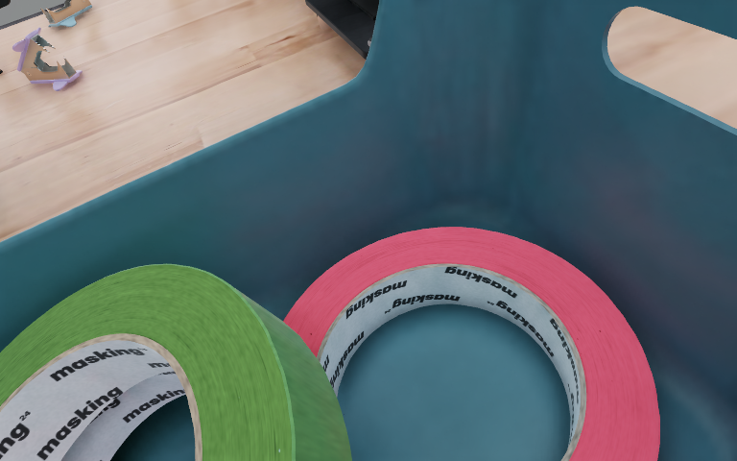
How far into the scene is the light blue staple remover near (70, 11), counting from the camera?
51.7 centimetres

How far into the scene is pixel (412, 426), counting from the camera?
16.3 centimetres

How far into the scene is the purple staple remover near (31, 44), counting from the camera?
38.9 centimetres

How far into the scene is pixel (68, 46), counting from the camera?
47.3 centimetres

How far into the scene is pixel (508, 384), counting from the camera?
16.6 centimetres

